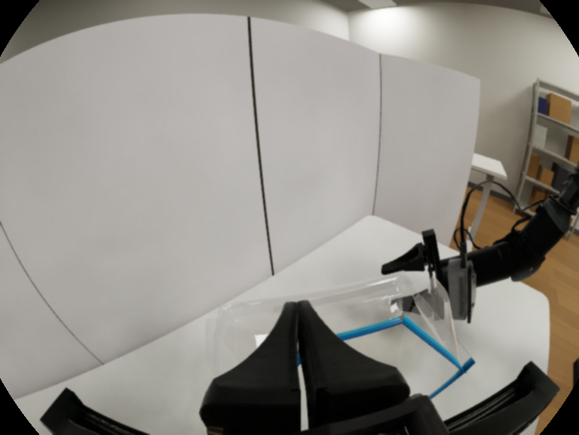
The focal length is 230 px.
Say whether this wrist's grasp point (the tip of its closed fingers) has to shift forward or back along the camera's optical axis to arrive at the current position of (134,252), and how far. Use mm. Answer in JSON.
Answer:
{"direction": "forward", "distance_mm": 157}

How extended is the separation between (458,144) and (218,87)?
2.450 ft

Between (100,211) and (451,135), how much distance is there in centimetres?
88.7

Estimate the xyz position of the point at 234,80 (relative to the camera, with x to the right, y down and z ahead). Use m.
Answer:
(-0.078, -0.192, 0.275)

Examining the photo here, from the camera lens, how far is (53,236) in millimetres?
176

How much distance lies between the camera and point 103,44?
14.5 cm

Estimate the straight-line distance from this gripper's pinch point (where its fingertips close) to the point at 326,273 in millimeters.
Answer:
364

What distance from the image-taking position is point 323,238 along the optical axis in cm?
55.1

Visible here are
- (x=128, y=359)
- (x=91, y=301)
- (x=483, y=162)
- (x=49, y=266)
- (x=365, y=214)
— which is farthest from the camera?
(x=483, y=162)

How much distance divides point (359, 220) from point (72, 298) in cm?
69.4

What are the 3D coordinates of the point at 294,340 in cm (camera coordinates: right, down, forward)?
(0.2, 4.1, 6.9)

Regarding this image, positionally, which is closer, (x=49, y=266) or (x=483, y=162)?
(x=49, y=266)

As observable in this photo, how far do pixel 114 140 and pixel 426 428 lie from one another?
12.69 inches

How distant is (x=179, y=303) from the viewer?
13.42 inches

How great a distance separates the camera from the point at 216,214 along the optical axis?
33.7 centimetres

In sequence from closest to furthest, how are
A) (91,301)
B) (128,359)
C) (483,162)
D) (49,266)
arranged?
(49,266) < (91,301) < (128,359) < (483,162)

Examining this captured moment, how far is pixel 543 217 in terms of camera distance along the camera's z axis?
166 mm

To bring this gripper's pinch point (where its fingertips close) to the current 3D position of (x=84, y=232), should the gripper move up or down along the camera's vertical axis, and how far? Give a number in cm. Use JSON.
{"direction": "up", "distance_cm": 3.0}

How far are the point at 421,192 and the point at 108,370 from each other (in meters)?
0.936

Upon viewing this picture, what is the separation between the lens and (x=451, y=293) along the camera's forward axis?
0.210m

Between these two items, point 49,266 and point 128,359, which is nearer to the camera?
point 49,266

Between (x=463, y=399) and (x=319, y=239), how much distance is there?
0.452m

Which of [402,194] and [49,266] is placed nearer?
[49,266]

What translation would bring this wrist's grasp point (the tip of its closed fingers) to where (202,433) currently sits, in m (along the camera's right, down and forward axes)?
(-0.117, 0.230, 0.077)

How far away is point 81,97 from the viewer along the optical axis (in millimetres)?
156

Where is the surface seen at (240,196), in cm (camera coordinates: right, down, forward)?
(-7.7, -3.3, 35.5)

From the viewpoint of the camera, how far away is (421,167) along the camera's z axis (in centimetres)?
63.4
